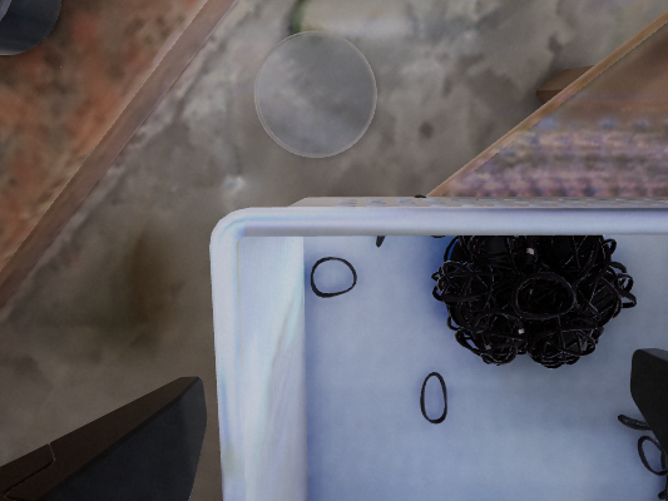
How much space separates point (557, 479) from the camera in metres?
0.25

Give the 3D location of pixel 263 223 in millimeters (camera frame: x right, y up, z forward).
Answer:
(-15, 6, 121)

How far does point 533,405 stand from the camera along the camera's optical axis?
246mm

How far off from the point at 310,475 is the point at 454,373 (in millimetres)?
81

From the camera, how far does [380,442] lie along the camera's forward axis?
0.25 metres

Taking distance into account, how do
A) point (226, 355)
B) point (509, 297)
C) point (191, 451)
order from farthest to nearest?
point (509, 297), point (226, 355), point (191, 451)

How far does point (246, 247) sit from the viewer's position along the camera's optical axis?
0.436 feet

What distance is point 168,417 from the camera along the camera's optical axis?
0.302ft

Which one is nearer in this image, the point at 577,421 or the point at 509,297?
the point at 509,297

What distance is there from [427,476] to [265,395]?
0.13 metres

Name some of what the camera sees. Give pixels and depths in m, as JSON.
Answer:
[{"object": "clear lid", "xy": [326, 114], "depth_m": 0.374}, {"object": "clear cup", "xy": [20, 20], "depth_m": 0.265}]

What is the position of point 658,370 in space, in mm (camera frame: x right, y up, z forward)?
(60, -22, 101)

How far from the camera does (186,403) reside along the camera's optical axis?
0.327 ft

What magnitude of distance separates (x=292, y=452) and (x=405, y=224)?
123 millimetres

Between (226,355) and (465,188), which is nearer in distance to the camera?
(226,355)

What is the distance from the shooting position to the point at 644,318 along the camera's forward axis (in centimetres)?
23.7

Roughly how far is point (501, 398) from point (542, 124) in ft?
0.39

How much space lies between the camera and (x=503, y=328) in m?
0.21
